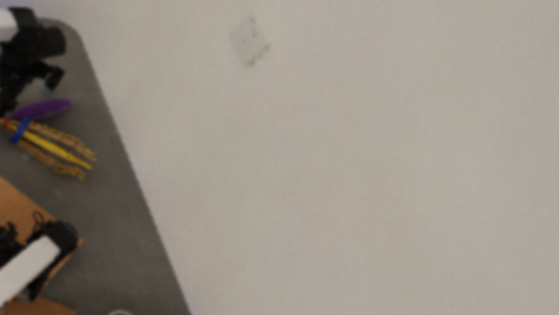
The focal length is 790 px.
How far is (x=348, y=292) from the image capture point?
155.2 cm

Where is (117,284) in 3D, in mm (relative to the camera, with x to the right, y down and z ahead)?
(-345, 276, 1780)

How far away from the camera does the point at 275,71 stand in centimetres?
166.3

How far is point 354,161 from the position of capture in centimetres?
153.3

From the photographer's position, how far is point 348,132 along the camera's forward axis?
1539mm

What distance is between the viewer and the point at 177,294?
6.134ft

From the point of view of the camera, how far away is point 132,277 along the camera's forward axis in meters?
1.814

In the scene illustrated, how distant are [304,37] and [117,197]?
24.38 inches

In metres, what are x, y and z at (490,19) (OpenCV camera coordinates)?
(0.362, -0.237, 1.325)

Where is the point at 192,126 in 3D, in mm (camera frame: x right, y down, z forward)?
(-193, -70, 1842)

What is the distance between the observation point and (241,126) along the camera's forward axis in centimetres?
173.6

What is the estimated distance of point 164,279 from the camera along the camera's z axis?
1.869 meters

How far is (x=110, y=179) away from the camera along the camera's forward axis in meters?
1.925
